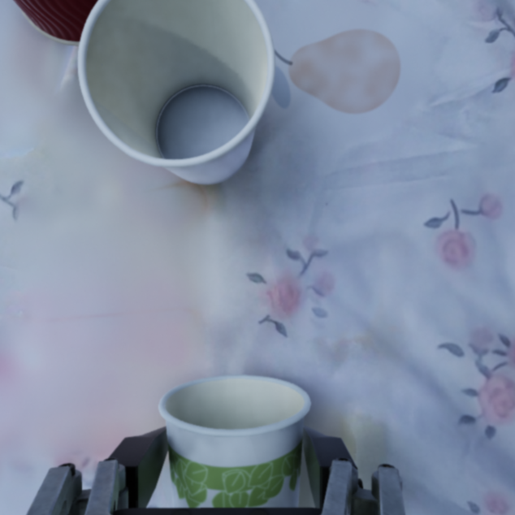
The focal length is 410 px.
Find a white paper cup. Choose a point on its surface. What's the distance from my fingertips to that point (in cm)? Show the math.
Where the fingertips would meet: pixel (236, 429), depth ≈ 20.1 cm
White paper cup: pixel (183, 28), depth ≈ 17.0 cm
Forward = object depth − fingertip depth = 17.0 − 20.1 = -3.1 cm
Right of the fingertips ≈ -2.1 cm
Down from the fingertips ≈ -17.7 cm
Distance = √(forward² + right² + down²) = √((-3.1)² + (-2.1)² + (-17.7)²) = 18.1 cm
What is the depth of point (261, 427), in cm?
15.4
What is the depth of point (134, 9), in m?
0.151
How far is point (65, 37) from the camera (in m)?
0.218
